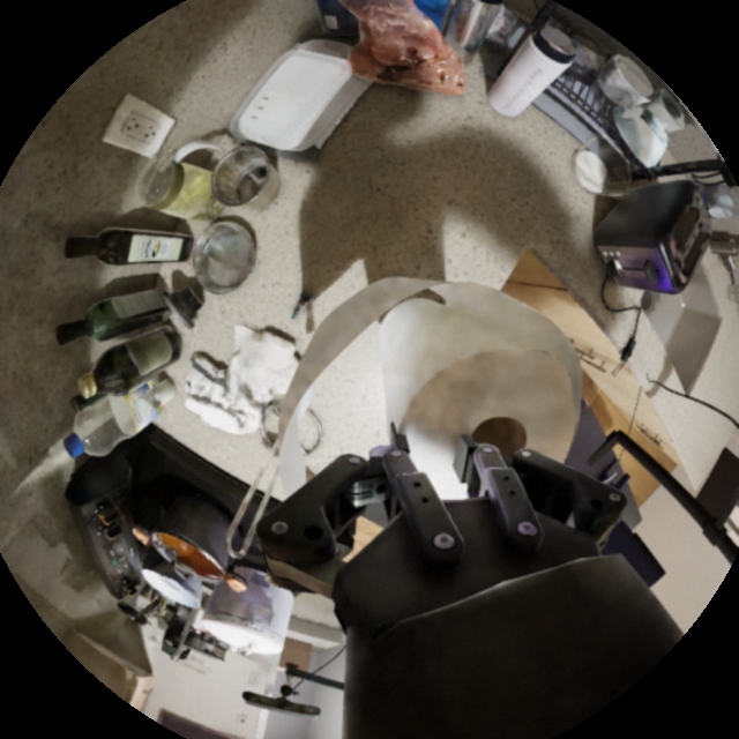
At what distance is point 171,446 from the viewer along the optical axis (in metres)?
0.57

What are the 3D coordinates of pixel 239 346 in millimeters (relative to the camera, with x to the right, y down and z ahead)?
(-250, -43, 506)

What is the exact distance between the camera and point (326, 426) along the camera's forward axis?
0.56 metres

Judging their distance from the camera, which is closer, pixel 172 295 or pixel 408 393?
pixel 408 393

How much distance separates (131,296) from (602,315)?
926 millimetres

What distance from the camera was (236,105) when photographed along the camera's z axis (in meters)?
0.32

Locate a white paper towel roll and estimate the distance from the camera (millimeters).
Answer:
[446,388], 132 millimeters

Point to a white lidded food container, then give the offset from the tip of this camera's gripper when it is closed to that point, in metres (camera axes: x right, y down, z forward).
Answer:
(278, 103), offset (-0.199, -0.528, 0.172)

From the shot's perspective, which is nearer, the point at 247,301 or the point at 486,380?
the point at 486,380

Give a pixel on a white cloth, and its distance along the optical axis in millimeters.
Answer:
(265, 352), 475 millimeters

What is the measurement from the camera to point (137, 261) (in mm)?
311

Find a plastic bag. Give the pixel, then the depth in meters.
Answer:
(407, 62), 0.273 meters

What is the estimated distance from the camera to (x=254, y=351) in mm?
477

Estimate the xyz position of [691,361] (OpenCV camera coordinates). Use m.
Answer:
(1.166, -0.027, 0.547)

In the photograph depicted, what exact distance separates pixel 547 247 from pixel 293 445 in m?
0.53

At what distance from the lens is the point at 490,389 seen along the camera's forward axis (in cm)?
13.3

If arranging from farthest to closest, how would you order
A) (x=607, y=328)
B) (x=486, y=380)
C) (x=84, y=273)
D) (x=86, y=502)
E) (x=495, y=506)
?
(x=607, y=328) > (x=86, y=502) > (x=84, y=273) > (x=486, y=380) > (x=495, y=506)

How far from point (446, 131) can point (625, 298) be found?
0.52 meters

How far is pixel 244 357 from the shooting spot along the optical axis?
1.618 feet

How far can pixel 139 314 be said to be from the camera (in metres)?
0.37

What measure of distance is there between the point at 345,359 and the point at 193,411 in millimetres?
371
